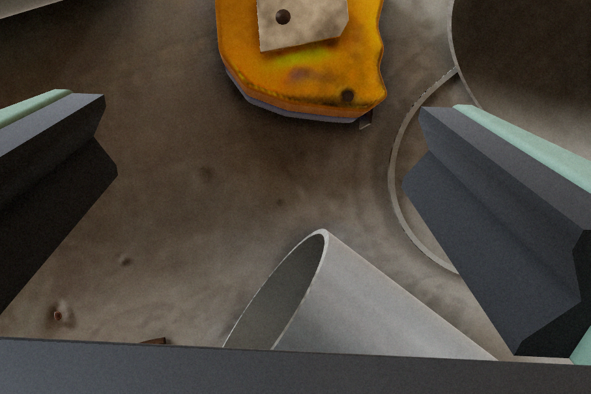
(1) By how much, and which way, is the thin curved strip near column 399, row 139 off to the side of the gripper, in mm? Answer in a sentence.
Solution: The lateral offset of the thin curved strip near column 399, row 139 from the gripper fingertips is 64 millimeters right.
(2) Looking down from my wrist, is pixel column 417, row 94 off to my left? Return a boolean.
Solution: false
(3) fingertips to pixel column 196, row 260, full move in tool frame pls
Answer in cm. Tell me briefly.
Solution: Move 3.2 centimeters left, 8.3 centimeters down and 4.1 centimeters forward.
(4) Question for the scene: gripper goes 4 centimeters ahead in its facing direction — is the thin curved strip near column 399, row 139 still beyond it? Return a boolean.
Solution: true
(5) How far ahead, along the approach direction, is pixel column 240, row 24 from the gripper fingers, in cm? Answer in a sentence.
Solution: The axial distance from the jaws to pixel column 240, row 24 is 6.1 centimeters.
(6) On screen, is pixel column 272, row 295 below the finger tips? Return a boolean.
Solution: True.
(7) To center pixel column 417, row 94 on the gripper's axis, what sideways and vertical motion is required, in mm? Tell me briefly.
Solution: Move 73 millimeters right and 10 millimeters down.
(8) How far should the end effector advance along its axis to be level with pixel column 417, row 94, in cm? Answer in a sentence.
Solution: Along where the gripper points, the separation between its tips and pixel column 417, row 94 is 8.1 centimeters.
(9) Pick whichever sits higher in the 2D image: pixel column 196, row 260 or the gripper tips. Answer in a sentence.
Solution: The gripper tips are higher in the 2D image.
